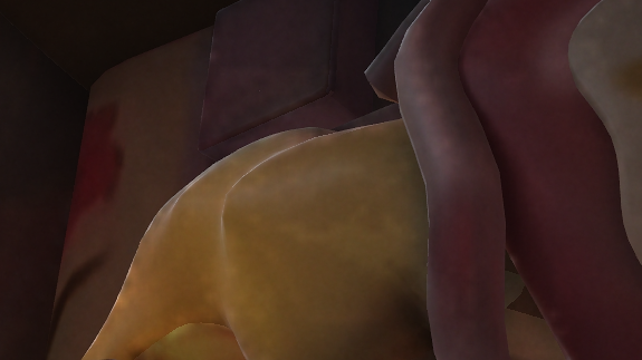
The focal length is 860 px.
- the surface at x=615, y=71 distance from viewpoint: 23.5 centimeters
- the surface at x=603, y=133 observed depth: 23.5 centimeters
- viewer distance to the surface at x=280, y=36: 45.5 centimeters
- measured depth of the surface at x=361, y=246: 25.8 centimeters
